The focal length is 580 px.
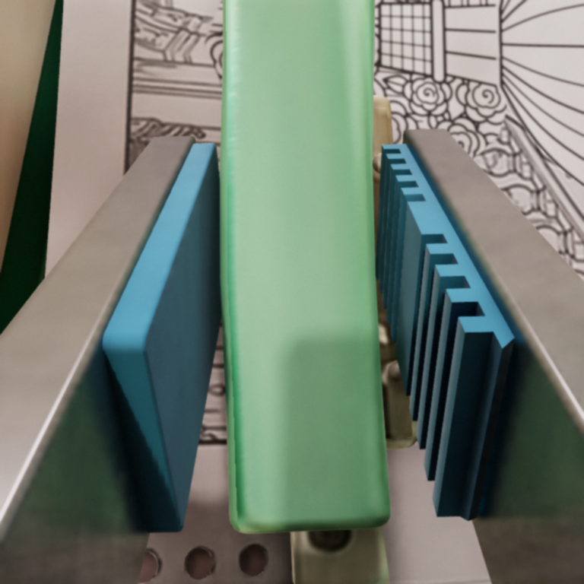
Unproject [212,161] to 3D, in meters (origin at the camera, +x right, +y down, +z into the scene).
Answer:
(-0.010, -0.017, 0.076)

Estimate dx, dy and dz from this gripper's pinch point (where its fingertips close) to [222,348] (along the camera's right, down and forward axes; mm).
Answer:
(-15, 23, 27)

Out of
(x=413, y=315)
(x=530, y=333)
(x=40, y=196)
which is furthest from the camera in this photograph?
(x=40, y=196)

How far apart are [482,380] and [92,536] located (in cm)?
2.9

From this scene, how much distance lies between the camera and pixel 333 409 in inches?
2.48

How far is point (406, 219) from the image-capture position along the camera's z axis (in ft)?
0.20

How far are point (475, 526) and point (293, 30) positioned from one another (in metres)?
0.06

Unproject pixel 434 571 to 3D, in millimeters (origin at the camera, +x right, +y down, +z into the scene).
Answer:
(27, 53, 110)

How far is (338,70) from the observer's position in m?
0.07

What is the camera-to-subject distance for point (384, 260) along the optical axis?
8.1 cm

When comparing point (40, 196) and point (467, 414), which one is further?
point (40, 196)

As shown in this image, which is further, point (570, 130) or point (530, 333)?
point (570, 130)

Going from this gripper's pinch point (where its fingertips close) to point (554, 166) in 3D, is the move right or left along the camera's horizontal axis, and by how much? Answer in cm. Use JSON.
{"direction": "right", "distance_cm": 5.9}

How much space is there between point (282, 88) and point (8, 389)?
1.82 inches

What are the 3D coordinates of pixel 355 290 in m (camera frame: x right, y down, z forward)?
(0.007, 0.000, 0.065)

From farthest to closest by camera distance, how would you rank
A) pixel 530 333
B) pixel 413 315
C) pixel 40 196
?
1. pixel 40 196
2. pixel 413 315
3. pixel 530 333

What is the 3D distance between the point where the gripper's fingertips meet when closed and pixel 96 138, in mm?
55

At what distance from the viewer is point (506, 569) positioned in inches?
1.71

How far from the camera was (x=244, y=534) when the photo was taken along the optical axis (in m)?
0.10

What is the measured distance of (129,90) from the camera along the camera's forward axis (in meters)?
0.12

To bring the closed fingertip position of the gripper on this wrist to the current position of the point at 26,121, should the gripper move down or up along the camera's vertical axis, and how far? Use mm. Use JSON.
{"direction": "up", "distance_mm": 24}

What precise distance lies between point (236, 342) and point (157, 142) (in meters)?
0.03

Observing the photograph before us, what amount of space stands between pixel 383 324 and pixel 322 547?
3.8cm

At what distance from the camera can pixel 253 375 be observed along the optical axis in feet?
0.21

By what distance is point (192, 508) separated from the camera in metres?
0.10

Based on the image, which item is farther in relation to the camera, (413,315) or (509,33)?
(509,33)

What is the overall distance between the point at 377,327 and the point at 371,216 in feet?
0.04
